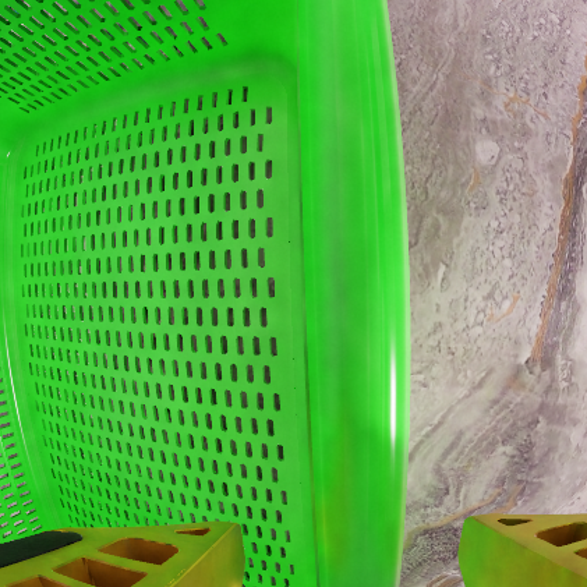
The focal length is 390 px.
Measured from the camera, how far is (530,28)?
11.9 centimetres

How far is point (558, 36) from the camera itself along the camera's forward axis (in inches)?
4.57

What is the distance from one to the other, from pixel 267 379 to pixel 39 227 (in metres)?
0.161

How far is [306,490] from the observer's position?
15.8 cm

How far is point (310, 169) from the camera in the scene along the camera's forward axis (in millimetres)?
53

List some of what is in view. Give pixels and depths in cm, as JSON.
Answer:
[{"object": "green plastic basket", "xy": [340, 135], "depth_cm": 4.9}]

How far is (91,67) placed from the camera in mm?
145

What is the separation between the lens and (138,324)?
0.572ft

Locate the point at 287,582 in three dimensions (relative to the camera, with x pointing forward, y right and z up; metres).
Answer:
(0.170, -0.007, -0.156)

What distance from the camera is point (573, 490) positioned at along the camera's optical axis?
0.422ft

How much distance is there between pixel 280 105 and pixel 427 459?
16.1 cm

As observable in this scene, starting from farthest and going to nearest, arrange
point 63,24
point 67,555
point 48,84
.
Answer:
point 48,84
point 63,24
point 67,555

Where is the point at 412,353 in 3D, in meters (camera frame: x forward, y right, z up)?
(0.146, 0.046, -0.024)

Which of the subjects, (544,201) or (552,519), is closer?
(552,519)

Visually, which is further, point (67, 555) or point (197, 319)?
point (197, 319)

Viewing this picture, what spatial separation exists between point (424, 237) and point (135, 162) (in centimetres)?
13.6

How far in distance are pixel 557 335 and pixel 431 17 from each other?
0.147 m

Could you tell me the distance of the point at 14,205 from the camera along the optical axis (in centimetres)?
19.8
